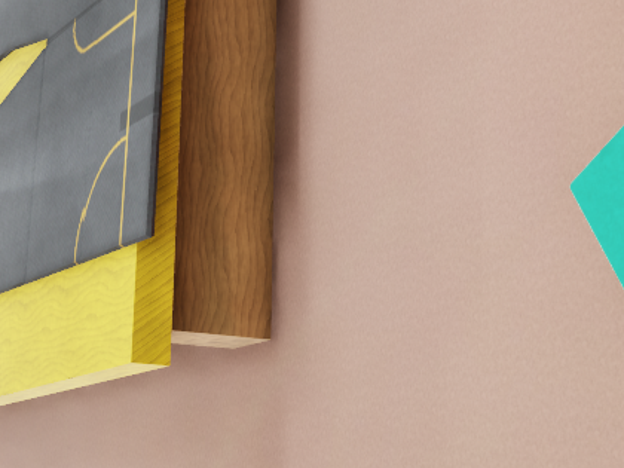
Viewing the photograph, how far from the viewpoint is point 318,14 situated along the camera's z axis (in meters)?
0.598

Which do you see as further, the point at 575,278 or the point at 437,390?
the point at 437,390

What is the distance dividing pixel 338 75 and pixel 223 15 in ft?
0.276

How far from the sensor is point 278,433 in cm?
57.6

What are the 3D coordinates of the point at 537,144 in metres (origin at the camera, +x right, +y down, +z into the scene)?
(0.088, -0.035, 0.442)

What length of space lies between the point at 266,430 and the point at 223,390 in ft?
0.175

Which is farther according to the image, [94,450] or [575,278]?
[94,450]

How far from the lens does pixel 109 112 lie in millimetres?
582

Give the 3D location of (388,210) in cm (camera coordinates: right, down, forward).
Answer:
(3.5, -1.1, 52.1)

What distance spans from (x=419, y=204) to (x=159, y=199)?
13.1 cm

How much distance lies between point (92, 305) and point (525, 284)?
23.8 cm

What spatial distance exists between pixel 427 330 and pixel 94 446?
36.1 cm

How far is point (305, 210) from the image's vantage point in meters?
0.583

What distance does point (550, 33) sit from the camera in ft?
1.455

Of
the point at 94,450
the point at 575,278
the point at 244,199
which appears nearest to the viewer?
the point at 575,278

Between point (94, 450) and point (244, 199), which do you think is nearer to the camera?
point (244, 199)

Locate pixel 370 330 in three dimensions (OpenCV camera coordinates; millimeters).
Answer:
(27, 44, 520)

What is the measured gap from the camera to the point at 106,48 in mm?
599

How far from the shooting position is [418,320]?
491mm

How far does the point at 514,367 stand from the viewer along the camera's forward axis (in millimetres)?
436

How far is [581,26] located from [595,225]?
11.8 centimetres

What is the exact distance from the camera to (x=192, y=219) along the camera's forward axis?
1.910 feet

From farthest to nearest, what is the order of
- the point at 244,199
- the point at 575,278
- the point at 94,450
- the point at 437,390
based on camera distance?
the point at 94,450
the point at 244,199
the point at 437,390
the point at 575,278
